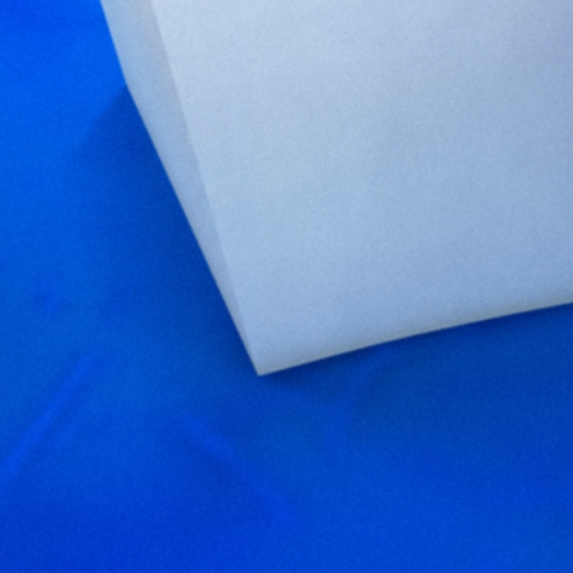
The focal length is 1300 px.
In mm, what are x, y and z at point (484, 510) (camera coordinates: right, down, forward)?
(38, 43, 264)

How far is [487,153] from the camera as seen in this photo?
0.27m

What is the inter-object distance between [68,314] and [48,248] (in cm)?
3.0

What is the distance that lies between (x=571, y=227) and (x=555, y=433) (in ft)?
0.15

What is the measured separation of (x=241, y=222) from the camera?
0.28 meters

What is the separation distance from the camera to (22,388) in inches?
12.37

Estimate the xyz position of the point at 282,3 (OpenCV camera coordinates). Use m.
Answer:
(-0.001, -0.054, 0.245)

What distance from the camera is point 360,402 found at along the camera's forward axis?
292 millimetres

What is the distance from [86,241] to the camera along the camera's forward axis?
0.35 metres

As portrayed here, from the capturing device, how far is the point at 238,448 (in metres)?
0.29

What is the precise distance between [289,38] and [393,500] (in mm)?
95

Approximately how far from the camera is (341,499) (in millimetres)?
272

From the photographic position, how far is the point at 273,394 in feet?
0.98

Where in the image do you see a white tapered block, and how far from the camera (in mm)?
(553,58), 261 mm
